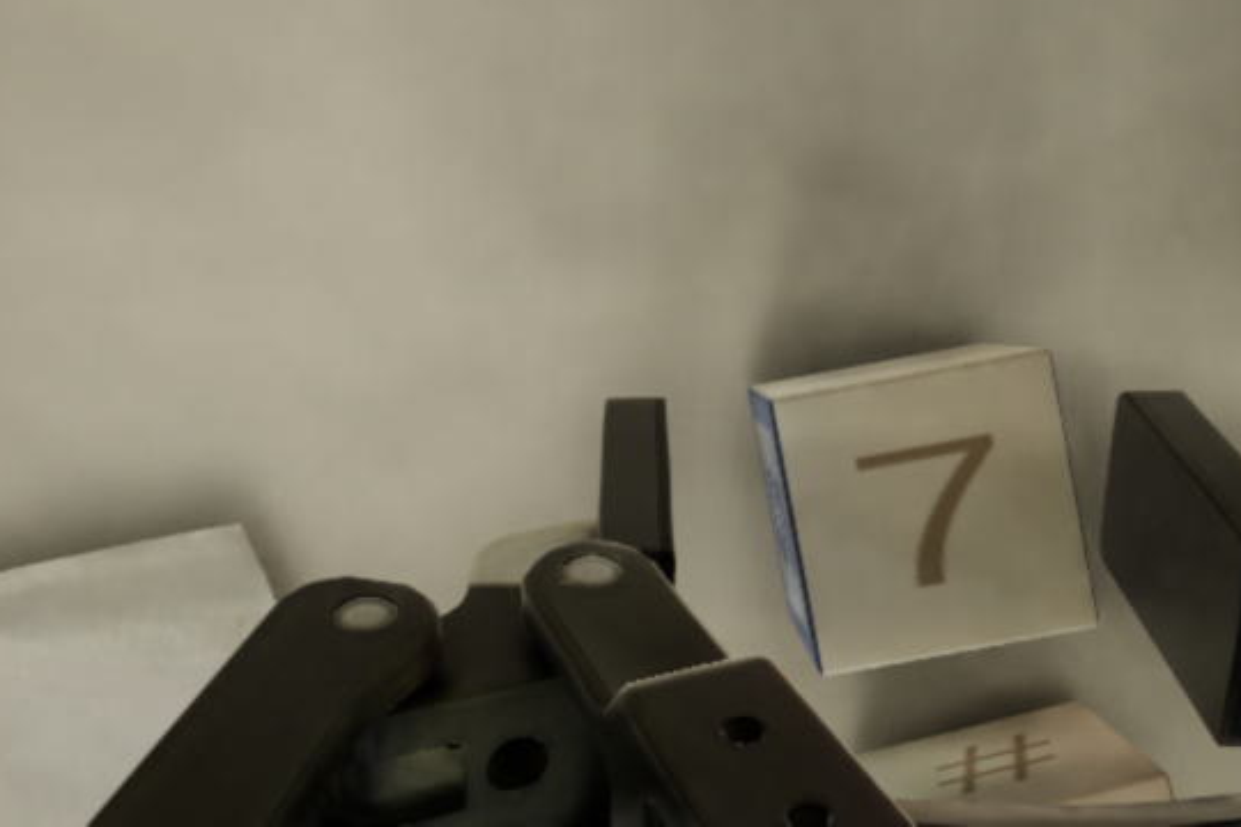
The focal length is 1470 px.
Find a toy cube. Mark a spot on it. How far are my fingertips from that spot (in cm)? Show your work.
Where the fingertips would meet: pixel (879, 464), depth: about 17.2 cm
Toy cube: pixel (890, 559), depth: about 15.5 cm
Ahead = object depth - fingertip depth = 15.5 - 17.2 = -1.7 cm
Right of the fingertips: about -0.2 cm
Down from the fingertips: about 0.9 cm
Straight-line distance = sqrt(ahead^2 + right^2 + down^2) = sqrt((-1.7)^2 + (-0.2)^2 + 0.9^2) = 1.9 cm
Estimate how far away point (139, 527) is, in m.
0.187
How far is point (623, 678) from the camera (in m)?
0.108
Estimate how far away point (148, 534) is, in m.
0.187
